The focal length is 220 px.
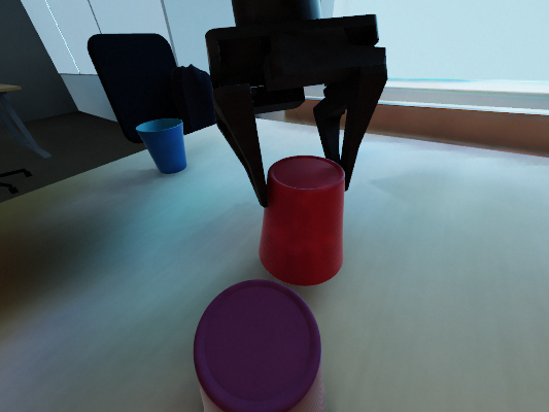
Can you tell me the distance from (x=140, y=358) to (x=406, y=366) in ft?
0.614

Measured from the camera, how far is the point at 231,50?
122 millimetres

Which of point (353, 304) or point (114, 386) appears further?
point (353, 304)

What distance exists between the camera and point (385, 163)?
0.403m

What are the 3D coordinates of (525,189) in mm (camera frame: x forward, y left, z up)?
(330, -344, 24)

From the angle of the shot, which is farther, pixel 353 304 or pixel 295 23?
pixel 353 304

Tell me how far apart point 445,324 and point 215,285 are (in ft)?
0.618

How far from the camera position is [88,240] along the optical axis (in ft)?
0.807

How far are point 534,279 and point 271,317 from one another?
0.257 m

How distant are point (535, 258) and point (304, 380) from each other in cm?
28.4

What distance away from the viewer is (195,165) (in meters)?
0.410

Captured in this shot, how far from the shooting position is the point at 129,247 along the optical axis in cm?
23.7

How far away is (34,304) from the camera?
0.180 m

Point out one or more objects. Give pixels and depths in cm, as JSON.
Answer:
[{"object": "blue plastic cup", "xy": [165, 151], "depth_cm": 35.2}, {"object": "pinkish-red plastic cup", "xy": [297, 191], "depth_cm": 13.4}]

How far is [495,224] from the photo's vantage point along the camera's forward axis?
0.271 metres

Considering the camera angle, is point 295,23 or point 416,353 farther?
point 416,353

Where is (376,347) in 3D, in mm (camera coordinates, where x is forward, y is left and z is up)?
(163, -72, -102)

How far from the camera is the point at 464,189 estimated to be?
33.2cm
